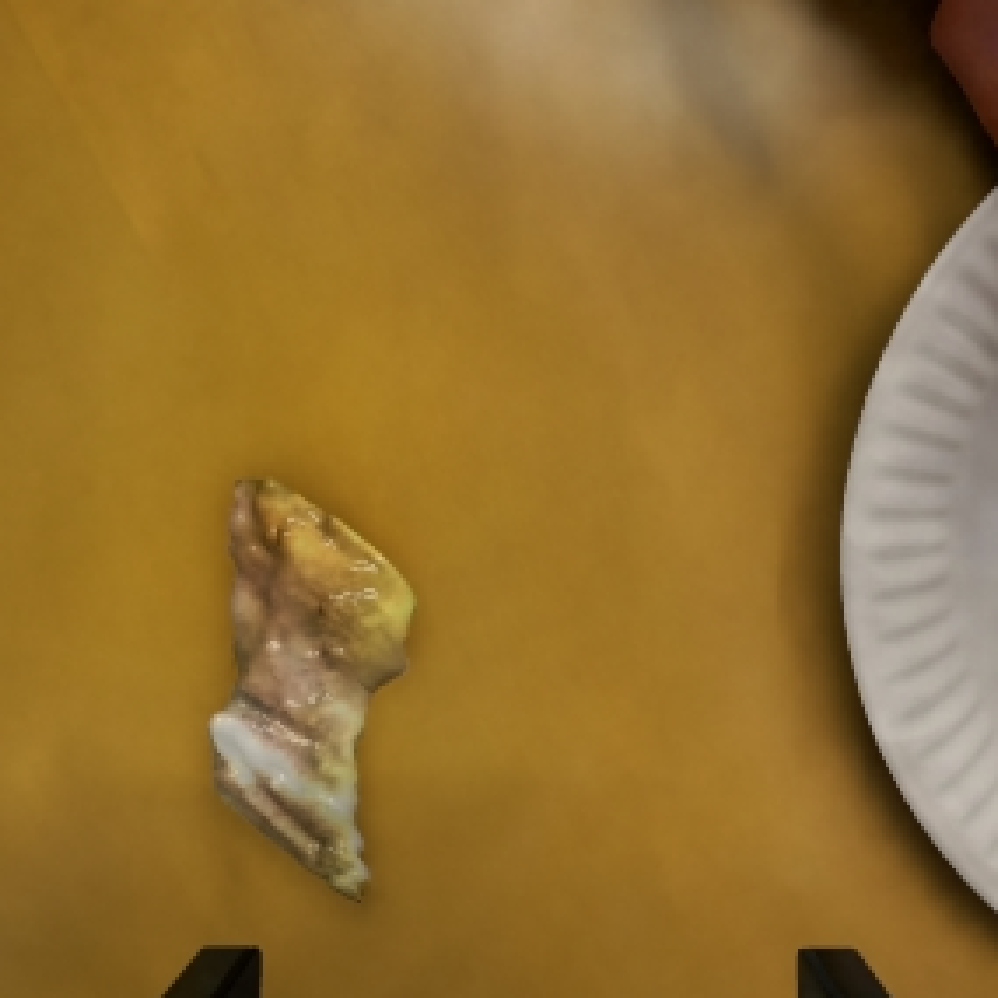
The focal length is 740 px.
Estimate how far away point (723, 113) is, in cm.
17.4
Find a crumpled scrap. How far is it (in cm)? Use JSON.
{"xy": [344, 604], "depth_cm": 17.2}
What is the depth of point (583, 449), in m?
0.18
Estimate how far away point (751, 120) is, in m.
0.17
